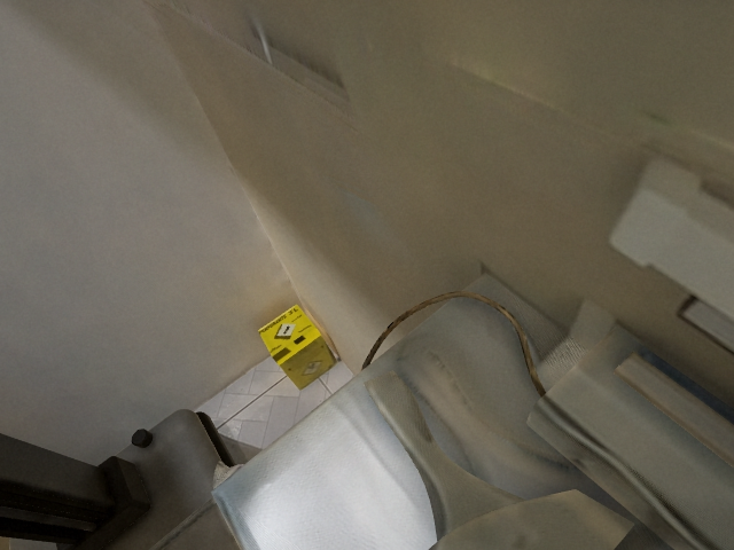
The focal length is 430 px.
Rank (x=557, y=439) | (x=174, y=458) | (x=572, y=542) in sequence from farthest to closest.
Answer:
(x=174, y=458), (x=557, y=439), (x=572, y=542)

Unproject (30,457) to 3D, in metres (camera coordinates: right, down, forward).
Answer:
(-0.592, 0.322, 0.753)

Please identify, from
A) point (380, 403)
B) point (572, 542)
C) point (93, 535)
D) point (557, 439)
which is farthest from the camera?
point (93, 535)

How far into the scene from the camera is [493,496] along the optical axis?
0.219m

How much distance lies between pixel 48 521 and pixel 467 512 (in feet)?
2.928

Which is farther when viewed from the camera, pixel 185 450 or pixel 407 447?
pixel 185 450

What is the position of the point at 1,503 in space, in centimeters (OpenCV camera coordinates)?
(-59.2, 37.1, 69.4)

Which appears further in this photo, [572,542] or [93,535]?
[93,535]

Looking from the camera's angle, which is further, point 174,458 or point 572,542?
point 174,458

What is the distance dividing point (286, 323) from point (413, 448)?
0.983 m

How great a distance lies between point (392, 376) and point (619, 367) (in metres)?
0.127

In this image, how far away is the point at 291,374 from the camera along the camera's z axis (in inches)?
47.64

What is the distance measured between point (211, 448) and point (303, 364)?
31.2 cm

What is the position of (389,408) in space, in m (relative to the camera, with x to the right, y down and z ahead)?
(0.014, 0.081, 0.261)

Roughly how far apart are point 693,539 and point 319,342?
3.452 feet

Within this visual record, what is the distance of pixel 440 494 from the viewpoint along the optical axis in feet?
0.735

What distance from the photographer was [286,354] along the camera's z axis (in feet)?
3.744

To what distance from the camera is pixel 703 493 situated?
19.3 cm

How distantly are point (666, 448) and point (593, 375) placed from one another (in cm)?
4.4

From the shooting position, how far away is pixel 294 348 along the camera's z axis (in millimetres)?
1148

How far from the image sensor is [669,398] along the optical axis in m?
0.195

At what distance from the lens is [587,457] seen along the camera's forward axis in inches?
8.43

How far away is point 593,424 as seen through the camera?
21.7cm
